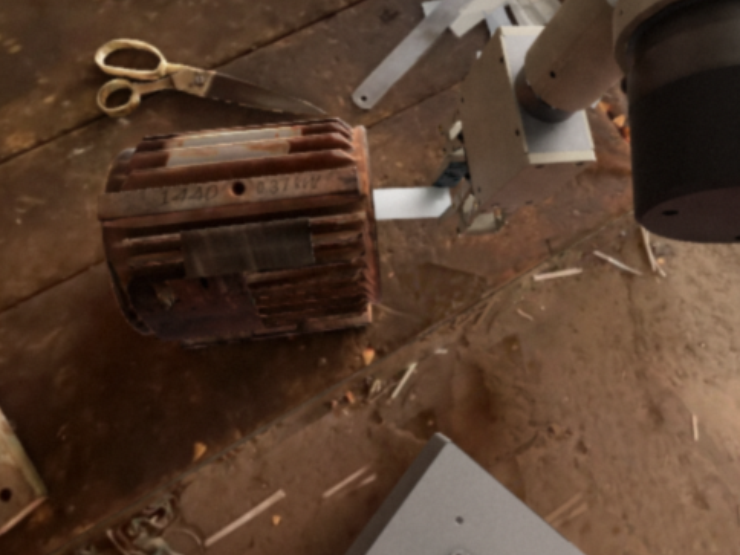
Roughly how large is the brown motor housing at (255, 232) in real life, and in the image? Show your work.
True span ≈ 17.4 cm
Opposite edges: (104, 248), (375, 221)
Span in pixels = √((375 - 104)² + (248 - 221)²) = 272 px
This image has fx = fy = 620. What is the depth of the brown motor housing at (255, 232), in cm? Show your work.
Depth = focal length · true span / span in pixels = 620 · 17.4 / 272 = 39.7 cm
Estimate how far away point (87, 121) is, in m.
0.58
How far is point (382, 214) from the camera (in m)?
0.48
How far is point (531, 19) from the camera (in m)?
0.64
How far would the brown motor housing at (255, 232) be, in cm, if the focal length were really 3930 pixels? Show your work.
Depth = focal length · true span / span in pixels = 3930 · 17.4 / 272 = 251.4 cm
